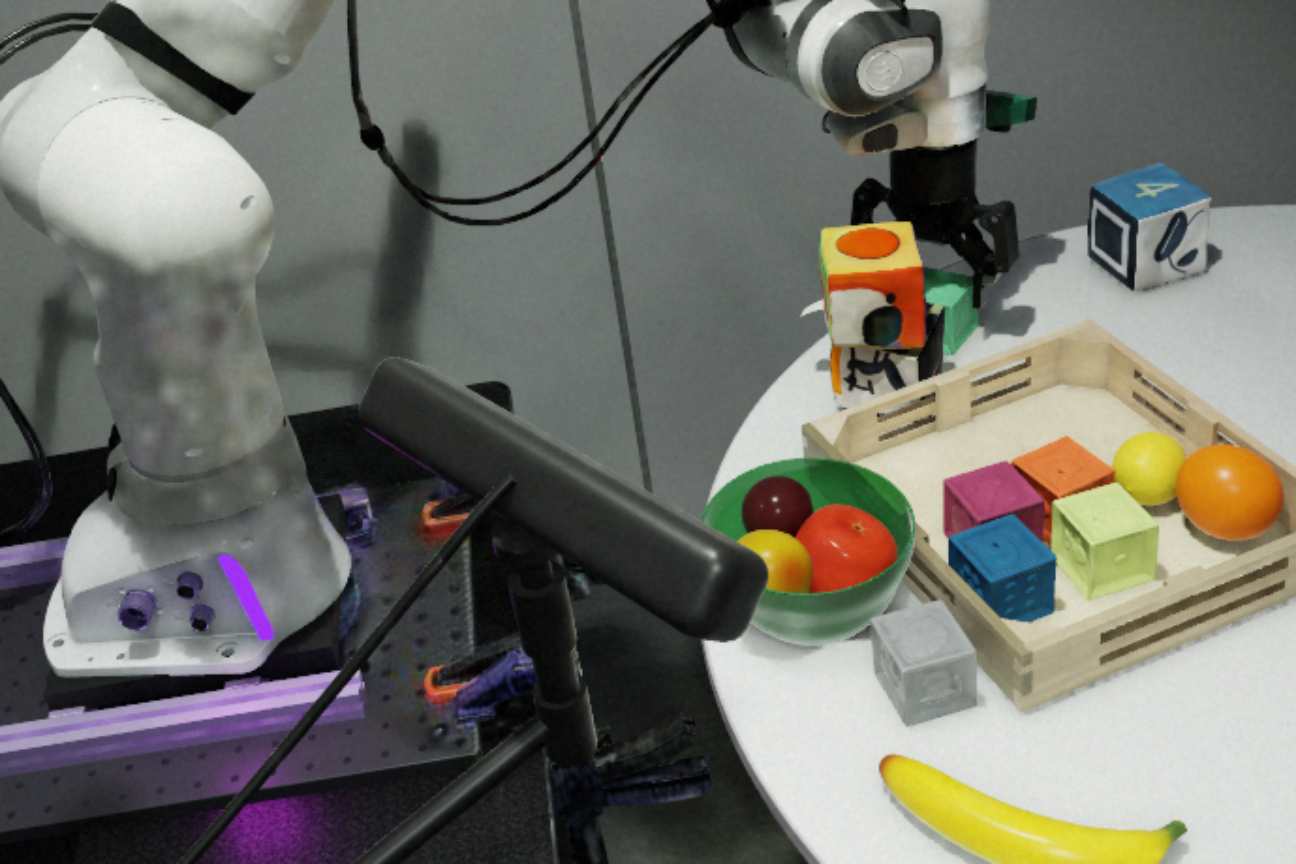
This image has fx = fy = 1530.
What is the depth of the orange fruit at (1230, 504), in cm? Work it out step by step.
Physical size ≈ 7.0 cm
Edge pixels: (1230, 445), (1230, 540)
Size in pixels = 540 − 445 = 95 px
Depth = focal length × physical size ÷ size in pixels = 1530 × 7.0 ÷ 95 = 112.7 cm
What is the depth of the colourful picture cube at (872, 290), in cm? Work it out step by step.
Physical size ≈ 10.6 cm
Edge pixels: (868, 223), (876, 347)
Size in pixels = √((876 − 868)² + (347 − 223)²) = 124 px
Depth = focal length × physical size ÷ size in pixels = 1530 × 10.6 ÷ 124 = 130.8 cm
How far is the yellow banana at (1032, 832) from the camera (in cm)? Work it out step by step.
Physical size ≈ 15.4 cm
Edge pixels: (898, 801), (1158, 862)
Size in pixels = √((1158 − 898)² + (862 − 801)²) = 267 px
Depth = focal length × physical size ÷ size in pixels = 1530 × 15.4 ÷ 267 = 88.2 cm
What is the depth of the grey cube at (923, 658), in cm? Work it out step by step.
Physical size ≈ 7.5 cm
Edge pixels: (909, 608), (941, 717)
Size in pixels = √((941 − 909)² + (717 − 608)²) = 114 px
Depth = focal length × physical size ÷ size in pixels = 1530 × 7.5 ÷ 114 = 100.7 cm
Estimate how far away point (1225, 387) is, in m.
1.30
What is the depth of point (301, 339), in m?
2.14
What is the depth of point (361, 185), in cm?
202.1
